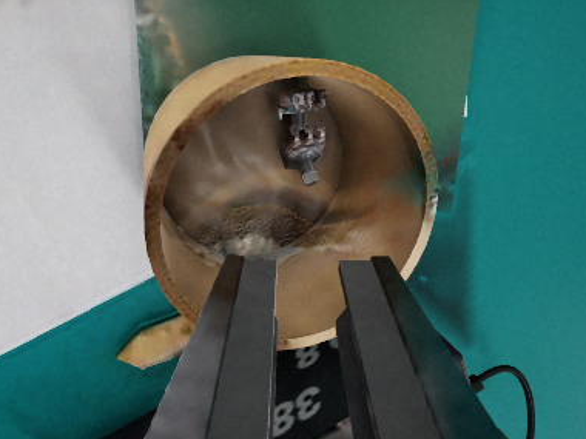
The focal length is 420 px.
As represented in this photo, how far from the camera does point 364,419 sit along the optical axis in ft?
0.240

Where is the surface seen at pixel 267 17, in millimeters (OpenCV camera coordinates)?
(-9, -75, 157)

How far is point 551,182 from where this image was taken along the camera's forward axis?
0.237 meters

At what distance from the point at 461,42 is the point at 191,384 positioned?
7.23 inches

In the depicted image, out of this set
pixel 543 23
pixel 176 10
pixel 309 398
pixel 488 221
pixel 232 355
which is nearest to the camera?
pixel 232 355

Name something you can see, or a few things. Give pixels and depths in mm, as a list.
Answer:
- potentiometer (296, 102): 145 mm

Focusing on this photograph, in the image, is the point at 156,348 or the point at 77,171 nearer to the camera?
the point at 77,171

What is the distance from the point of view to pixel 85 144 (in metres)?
0.156

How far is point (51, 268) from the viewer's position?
0.551 feet

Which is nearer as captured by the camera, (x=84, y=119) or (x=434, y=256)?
(x=84, y=119)

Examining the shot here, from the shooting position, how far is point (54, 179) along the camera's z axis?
15.7 centimetres

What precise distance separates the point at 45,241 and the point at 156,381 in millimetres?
85

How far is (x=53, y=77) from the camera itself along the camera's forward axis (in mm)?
145

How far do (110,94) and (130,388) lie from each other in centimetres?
13.4

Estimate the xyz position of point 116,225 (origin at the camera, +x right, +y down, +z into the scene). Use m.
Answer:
(-0.071, 0.002, 0.170)

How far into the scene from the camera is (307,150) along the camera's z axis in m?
0.159

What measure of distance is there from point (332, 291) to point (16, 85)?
131mm

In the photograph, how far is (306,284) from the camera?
0.538ft
